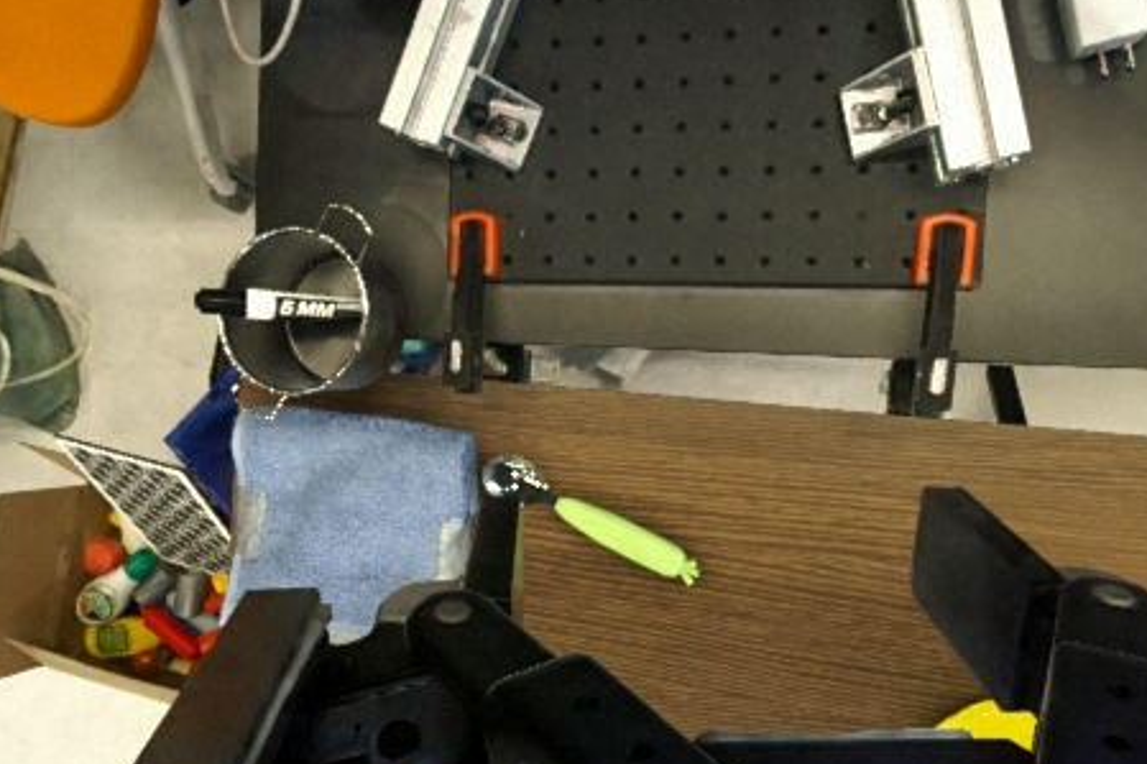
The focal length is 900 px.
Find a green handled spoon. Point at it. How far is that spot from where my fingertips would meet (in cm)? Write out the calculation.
Where the fingertips would meet: pixel (709, 520), depth ≈ 17.0 cm
Green handled spoon: pixel (642, 540), depth ≈ 56.5 cm
Ahead = object depth - fingertip depth = 56.5 - 17.0 = 39.5 cm
Right of the fingertips ≈ 2.2 cm
Down from the fingertips ≈ 5.1 cm
Total distance = √(ahead² + right² + down²) = √(39.5² + 2.2² + 5.1²) = 39.9 cm
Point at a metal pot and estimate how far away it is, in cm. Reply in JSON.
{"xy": [315, 254], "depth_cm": 57.8}
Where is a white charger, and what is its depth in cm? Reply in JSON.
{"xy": [1117, 3], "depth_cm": 45.8}
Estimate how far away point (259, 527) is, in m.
0.613
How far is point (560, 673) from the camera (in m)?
0.096
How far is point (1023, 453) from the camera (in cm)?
52.9
